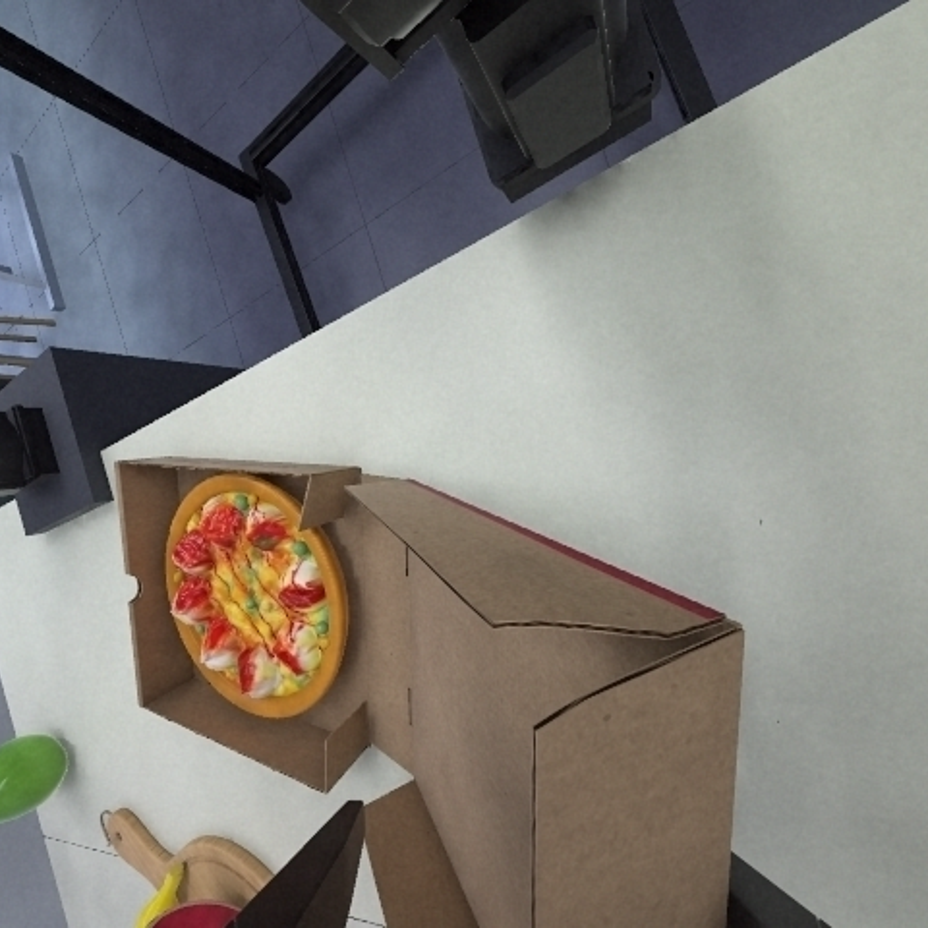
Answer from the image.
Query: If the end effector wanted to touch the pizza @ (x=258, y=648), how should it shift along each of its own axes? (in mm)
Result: You'd move 148 millimetres left, 58 millimetres down and 166 millimetres forward.
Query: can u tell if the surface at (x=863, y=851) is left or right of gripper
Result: I'm going with right.
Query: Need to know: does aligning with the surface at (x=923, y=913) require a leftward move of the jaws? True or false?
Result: False
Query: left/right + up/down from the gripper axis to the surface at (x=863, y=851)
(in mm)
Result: In the gripper's own frame, pointing the fingers straight at the surface at (x=863, y=851) calls for a shift of 149 millimetres right and 76 millimetres down.
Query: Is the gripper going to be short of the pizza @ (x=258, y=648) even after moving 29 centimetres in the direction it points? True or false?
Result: False
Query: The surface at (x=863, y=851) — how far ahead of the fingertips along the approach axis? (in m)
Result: I'd say 0.054 metres.
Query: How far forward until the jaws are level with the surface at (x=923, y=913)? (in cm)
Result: I'd say 4.5 centimetres.
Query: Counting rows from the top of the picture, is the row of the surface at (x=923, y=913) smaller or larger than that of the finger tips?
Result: The row number is larger for the surface at (x=923, y=913).
